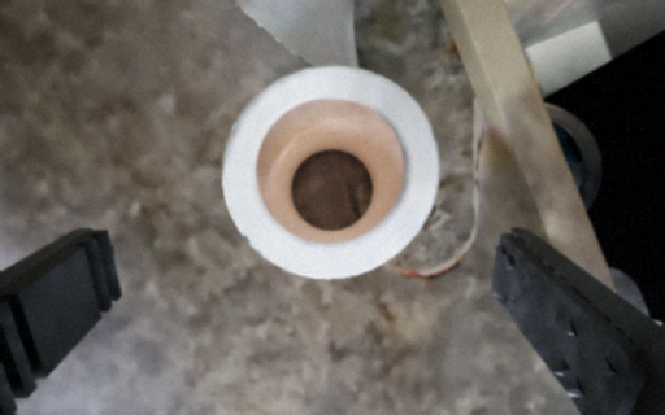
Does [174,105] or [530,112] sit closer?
[530,112]

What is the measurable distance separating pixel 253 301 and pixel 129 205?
0.092 meters

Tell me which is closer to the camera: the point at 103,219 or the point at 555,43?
the point at 103,219

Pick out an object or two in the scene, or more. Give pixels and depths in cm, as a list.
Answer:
- white paper roll (298, 108): 12.7 cm

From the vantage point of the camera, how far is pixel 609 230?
824 millimetres

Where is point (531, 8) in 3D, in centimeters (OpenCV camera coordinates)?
(41.5, -41.5, 79.3)

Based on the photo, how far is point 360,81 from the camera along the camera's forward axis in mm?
123

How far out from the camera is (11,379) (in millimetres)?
57

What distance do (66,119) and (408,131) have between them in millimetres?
209

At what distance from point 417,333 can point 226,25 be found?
21.2 cm

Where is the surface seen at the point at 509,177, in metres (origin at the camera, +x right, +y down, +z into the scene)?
(0.101, -0.017, 0.218)

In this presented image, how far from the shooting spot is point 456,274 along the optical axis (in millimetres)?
220

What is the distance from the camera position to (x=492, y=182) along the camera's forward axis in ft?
0.725

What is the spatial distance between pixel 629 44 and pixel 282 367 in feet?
4.450

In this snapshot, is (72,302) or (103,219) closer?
(72,302)

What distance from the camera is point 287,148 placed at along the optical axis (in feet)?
0.544

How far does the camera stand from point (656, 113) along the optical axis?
2.035ft

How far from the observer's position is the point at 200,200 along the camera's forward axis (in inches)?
8.73
